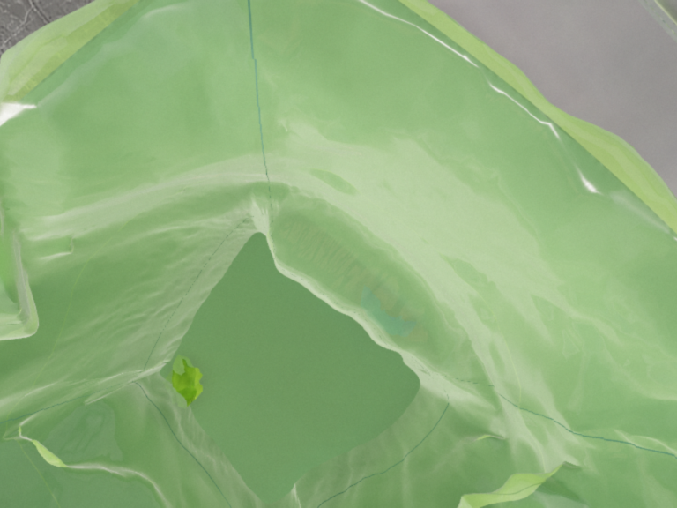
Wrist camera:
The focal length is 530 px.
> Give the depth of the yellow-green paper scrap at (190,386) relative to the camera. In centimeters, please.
Around 33.0 centimeters.
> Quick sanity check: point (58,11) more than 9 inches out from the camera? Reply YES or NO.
YES.
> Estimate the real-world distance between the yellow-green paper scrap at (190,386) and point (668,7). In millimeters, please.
Around 313 millimeters.
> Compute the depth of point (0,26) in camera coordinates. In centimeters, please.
Around 36.4 centimeters.
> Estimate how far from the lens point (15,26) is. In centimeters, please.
Around 36.5 centimeters.
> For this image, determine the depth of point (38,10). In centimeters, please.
Around 36.8 centimeters.
